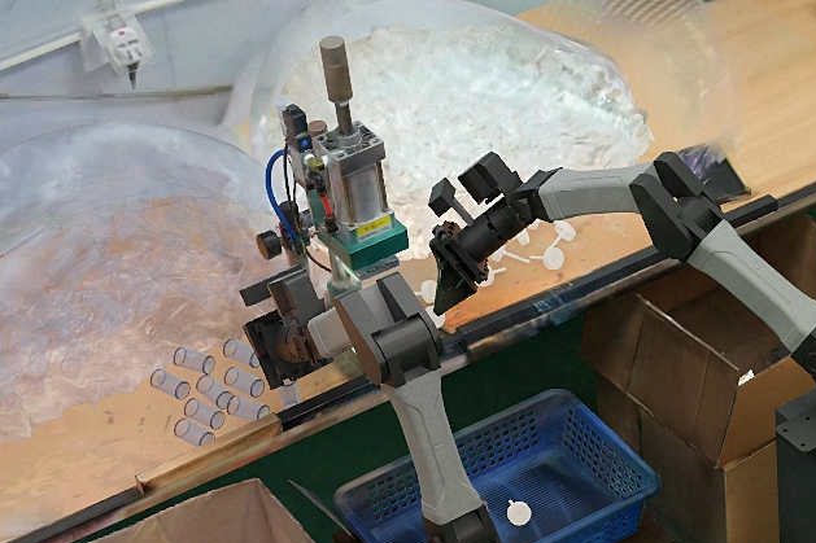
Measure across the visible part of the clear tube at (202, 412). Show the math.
Real size ≈ 6.2 cm
Edge pixels: (185, 404), (223, 423)
Size in the image = √((223 − 185)² + (423 − 404)²) = 42 px
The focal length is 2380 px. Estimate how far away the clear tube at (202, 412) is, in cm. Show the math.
Distance from the camera = focal length × real size ÷ size in the image = 2380 × 6.2 ÷ 42 = 351.3 cm
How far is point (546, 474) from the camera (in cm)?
359.0
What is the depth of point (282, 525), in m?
3.420
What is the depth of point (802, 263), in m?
3.885
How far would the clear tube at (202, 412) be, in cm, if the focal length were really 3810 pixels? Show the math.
Distance from the camera = focal length × real size ÷ size in the image = 3810 × 6.2 ÷ 42 = 562.4 cm
